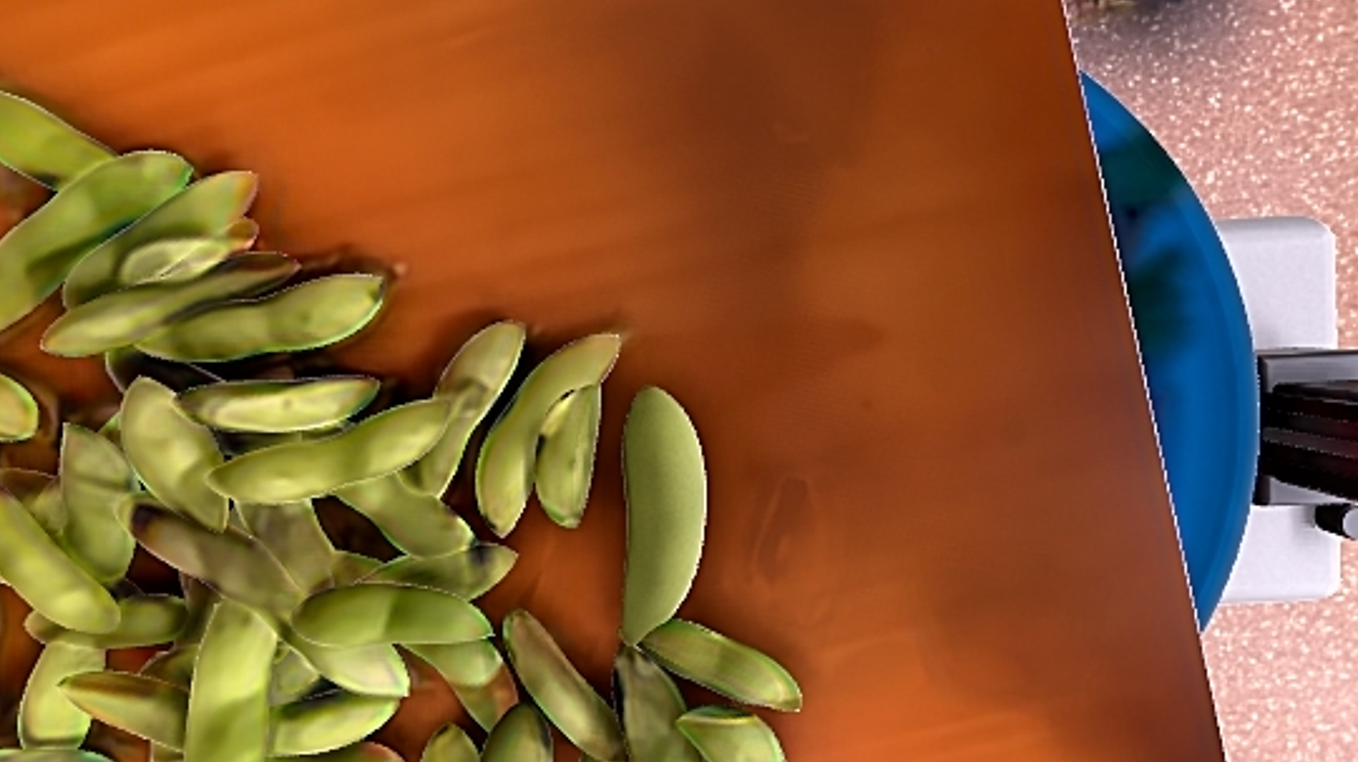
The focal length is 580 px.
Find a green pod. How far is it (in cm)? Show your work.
Position in the image: (670, 494)
Opposite edges: (663, 390), (663, 623)
Apparent span = 623 - 390 = 233 px
Actual span: about 4.4 cm
Depth = focal length * actual span / apparent span = 580 * 4.4 / 233 = 11.0 cm
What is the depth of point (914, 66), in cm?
11.3
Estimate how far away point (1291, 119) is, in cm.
85.8
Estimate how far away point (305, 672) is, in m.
0.112
